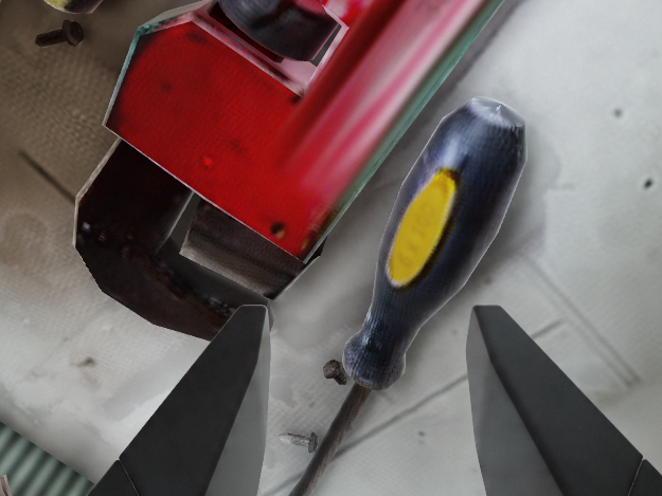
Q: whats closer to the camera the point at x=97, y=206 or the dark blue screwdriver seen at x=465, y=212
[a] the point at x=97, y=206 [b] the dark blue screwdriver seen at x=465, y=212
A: [b] the dark blue screwdriver seen at x=465, y=212
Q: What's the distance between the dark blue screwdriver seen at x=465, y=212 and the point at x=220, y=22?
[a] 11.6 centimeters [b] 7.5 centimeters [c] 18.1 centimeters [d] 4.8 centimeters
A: [b] 7.5 centimeters
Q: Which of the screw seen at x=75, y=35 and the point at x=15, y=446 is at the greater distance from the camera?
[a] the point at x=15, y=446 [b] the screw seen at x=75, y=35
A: [a] the point at x=15, y=446
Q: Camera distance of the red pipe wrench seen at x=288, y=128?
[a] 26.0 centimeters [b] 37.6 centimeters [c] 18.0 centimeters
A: [c] 18.0 centimeters
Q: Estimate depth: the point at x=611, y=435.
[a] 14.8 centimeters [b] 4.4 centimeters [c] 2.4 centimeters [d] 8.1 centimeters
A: [d] 8.1 centimeters
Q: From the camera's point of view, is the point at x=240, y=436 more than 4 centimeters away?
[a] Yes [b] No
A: [a] Yes
